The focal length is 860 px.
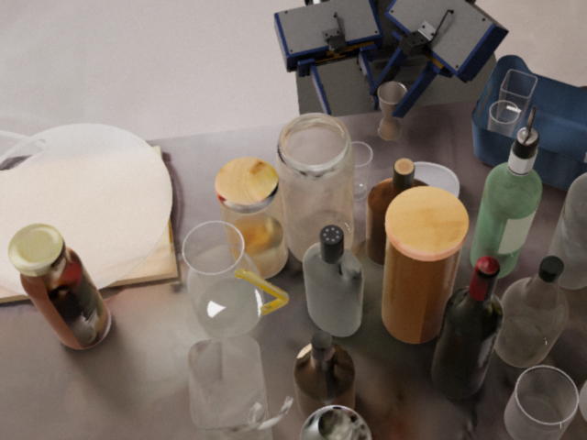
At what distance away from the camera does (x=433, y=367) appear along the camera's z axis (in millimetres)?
1186

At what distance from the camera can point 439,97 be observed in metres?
2.153

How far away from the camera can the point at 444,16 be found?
1.143m

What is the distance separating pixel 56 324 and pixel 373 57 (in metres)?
0.619

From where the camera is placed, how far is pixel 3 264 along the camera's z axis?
1.335 metres

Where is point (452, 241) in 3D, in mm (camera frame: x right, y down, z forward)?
(190, 26, 1023)

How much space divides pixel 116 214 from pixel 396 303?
1.605 ft

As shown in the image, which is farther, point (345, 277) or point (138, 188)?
point (138, 188)

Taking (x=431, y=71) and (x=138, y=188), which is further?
(x=138, y=188)

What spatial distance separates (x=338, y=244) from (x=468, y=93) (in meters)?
1.201

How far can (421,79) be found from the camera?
118.7 centimetres

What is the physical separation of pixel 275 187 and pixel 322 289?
151mm

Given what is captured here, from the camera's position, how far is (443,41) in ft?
3.795

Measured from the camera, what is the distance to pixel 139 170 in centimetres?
141.5

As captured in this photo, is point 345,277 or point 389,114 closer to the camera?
point 345,277

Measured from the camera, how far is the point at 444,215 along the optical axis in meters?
1.043

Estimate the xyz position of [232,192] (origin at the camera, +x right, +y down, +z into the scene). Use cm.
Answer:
(-8.2, -3.6, 115.7)
